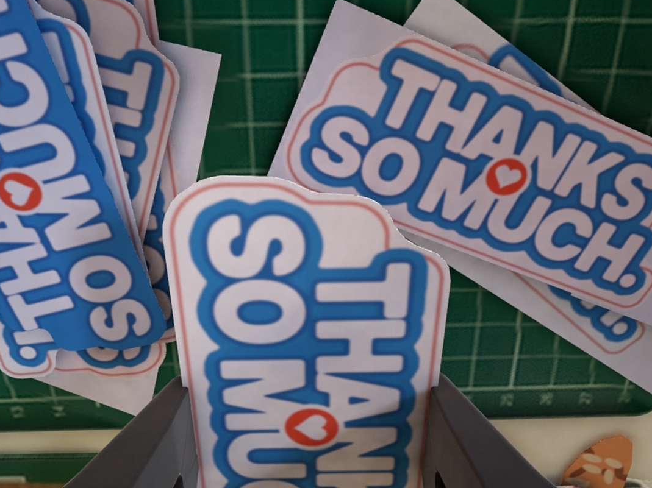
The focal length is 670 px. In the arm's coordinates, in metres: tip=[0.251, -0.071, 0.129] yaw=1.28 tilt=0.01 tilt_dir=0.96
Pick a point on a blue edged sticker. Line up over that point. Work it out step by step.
Blue edged sticker: at (55, 245)
Going straight down, the gripper lands at: (309, 260)
Offset right in the image ≈ -0.051 m
Offset up in the image ≈ 0.009 m
Image right, in the arm's axes = (cos(yaw), sin(yaw)) = (cos(1.28), sin(1.28)) = (0.287, 0.958)
Image up, in the arm's axes = (-sin(yaw), cos(yaw)) = (-0.958, 0.287)
Move = offset right × image right + offset up × image up = -0.051 × (0.287, 0.958) + 0.009 × (-0.958, 0.287) = (-0.023, -0.046) m
Goal = tip + move = (0.251, -0.071) + (-0.023, -0.046) = (0.228, -0.117) m
Length of the move = √((-0.023)² + (-0.046)²) = 0.051 m
Lined up before the move (within 0.02 m)? 0.051 ≥ 0.02, so no
